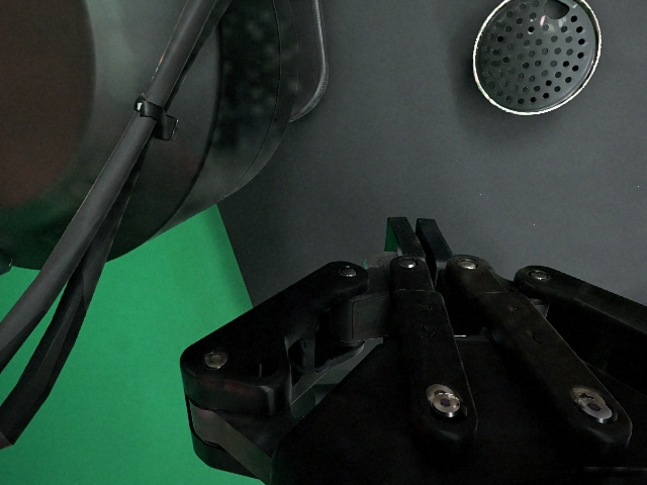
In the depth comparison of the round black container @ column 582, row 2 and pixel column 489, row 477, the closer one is pixel column 489, row 477.
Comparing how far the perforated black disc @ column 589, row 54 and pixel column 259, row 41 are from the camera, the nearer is pixel column 259, row 41.
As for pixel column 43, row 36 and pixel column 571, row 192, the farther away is pixel column 571, row 192.
